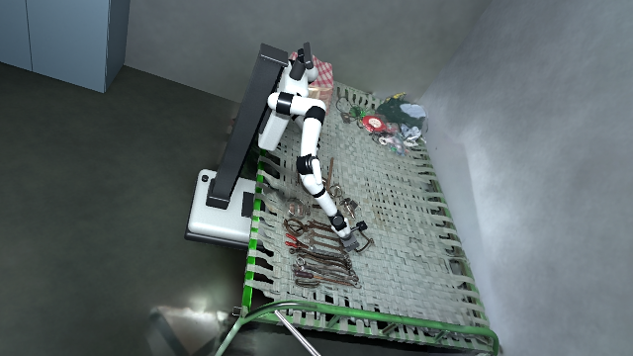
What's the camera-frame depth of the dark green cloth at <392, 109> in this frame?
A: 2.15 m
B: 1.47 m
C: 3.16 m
C
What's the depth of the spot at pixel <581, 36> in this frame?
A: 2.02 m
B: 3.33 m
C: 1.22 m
A
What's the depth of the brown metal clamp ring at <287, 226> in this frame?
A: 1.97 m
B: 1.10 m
A
